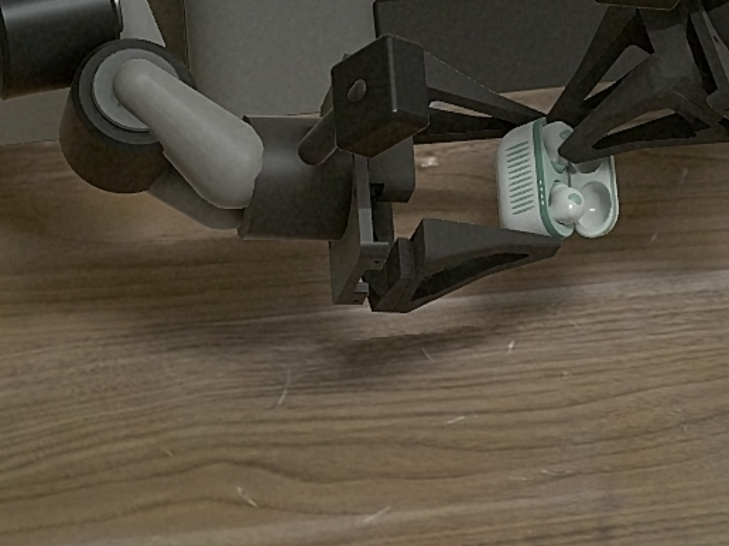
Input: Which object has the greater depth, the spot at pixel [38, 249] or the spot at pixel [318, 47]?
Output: the spot at pixel [318, 47]
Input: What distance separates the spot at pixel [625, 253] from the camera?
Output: around 1.69 meters
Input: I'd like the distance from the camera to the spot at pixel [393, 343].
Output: around 1.67 meters
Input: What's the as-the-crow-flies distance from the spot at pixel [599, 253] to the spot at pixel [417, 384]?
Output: around 0.11 meters
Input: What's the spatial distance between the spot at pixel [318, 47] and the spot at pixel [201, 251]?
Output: around 0.81 meters
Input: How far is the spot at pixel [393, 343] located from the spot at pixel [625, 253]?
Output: around 0.12 meters
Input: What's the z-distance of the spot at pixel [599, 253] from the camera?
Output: around 1.69 meters
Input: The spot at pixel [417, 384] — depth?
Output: around 1.66 meters
